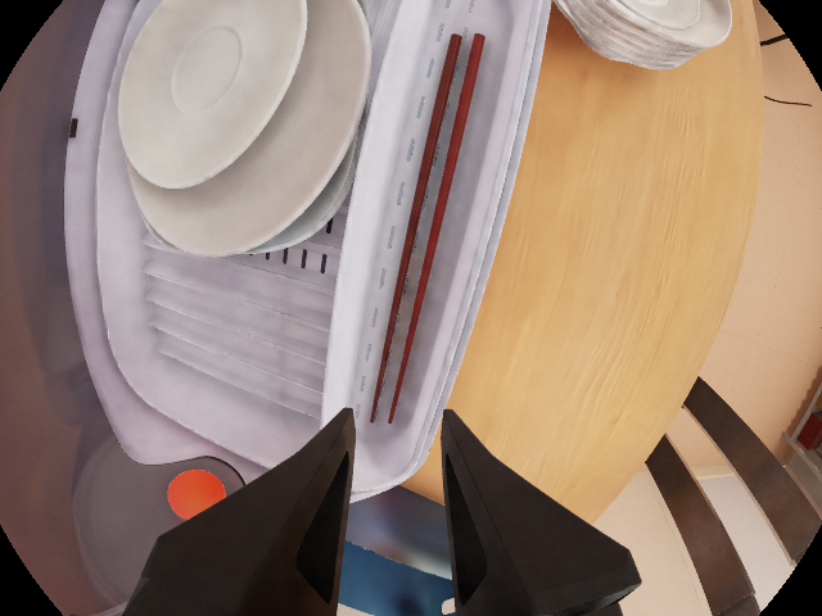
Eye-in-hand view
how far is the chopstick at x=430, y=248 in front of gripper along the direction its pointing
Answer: 8.8cm or so.
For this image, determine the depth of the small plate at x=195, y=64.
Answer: About 11.9cm from the camera.
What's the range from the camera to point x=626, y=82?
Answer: It's 14.8cm away.
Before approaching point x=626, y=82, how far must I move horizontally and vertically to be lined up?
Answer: 15.5cm right and 16.1cm up in the end effector's frame.
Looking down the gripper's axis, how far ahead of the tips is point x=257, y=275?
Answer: Roughly 11.0cm ahead of the tips.
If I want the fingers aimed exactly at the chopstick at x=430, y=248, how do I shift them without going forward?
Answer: You'd go 1.6cm right and 3.8cm up.
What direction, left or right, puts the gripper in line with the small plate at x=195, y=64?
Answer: It's left for the small plate at x=195, y=64.
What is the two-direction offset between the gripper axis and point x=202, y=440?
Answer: Translate 15.8cm left and 9.7cm down.
